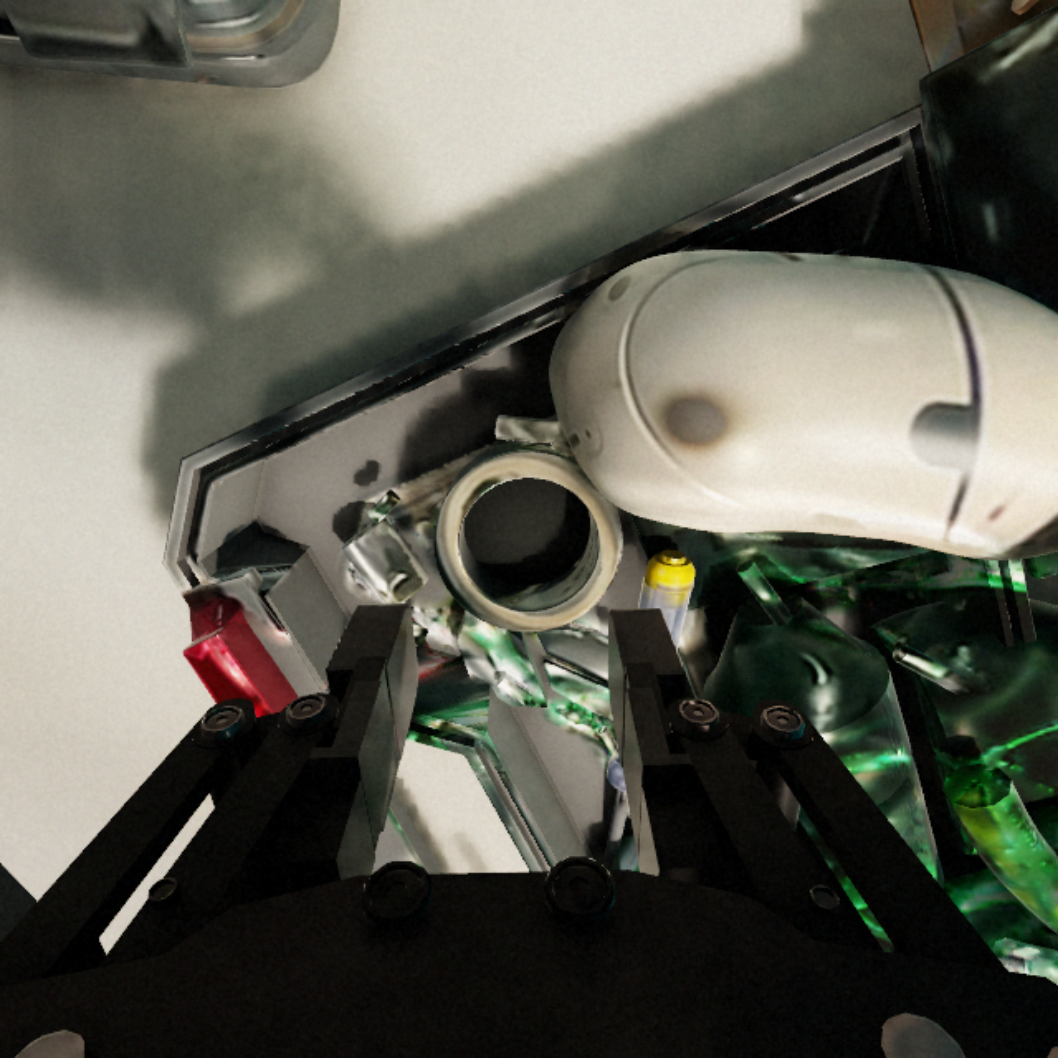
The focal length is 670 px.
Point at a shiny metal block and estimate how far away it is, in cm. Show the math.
Position in the image: (377, 564)
Edge pixels: (365, 580), (406, 547)
Span in the image = sqrt((406 - 365)**2 + (580 - 547)**2) = 53 px
Actual span ~ 1.5 cm
Distance = focal length * actual span / span in the image = 670 * 1.5 / 53 = 19.0 cm
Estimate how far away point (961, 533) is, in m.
0.146
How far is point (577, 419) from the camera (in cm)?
15.2
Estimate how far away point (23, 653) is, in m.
0.220
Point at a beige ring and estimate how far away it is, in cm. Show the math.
Position in the image: (533, 610)
Edge pixels: (463, 468), (586, 613)
Span in the image = sqrt((586 - 463)**2 + (613 - 468)**2) = 190 px
Actual span ~ 5.1 cm
Distance = focal length * actual span / span in the image = 670 * 5.1 / 190 = 18.0 cm
